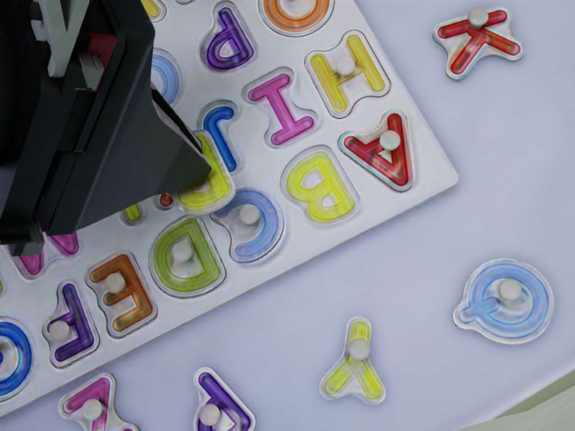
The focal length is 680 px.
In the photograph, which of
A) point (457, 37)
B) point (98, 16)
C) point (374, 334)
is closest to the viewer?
point (98, 16)

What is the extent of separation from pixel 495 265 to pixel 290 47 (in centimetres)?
17.0

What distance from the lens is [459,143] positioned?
1.238 feet

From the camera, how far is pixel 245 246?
0.376m

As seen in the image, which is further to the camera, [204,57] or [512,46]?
[204,57]

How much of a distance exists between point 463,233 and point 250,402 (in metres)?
0.146

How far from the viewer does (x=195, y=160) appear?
0.979 feet

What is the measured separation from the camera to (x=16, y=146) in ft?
0.703

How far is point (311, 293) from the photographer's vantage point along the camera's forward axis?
371mm

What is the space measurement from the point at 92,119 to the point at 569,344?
10.29 inches

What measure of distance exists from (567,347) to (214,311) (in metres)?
0.187

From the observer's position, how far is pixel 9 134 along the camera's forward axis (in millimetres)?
214

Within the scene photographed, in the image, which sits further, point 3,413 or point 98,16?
point 3,413

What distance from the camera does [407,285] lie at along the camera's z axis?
14.35 inches

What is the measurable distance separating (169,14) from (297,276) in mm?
180

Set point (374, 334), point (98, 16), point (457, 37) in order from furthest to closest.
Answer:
point (457, 37) > point (374, 334) > point (98, 16)

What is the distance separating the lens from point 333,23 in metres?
0.397

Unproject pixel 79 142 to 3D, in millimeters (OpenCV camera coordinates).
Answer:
(-69, -24, 225)

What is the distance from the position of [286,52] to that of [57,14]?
23.4cm

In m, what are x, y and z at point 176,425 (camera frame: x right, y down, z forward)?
(-0.060, 0.113, 0.367)

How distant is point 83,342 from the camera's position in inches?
14.86

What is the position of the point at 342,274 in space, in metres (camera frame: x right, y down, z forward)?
(0.030, 0.032, 0.371)

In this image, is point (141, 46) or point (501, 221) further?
point (501, 221)
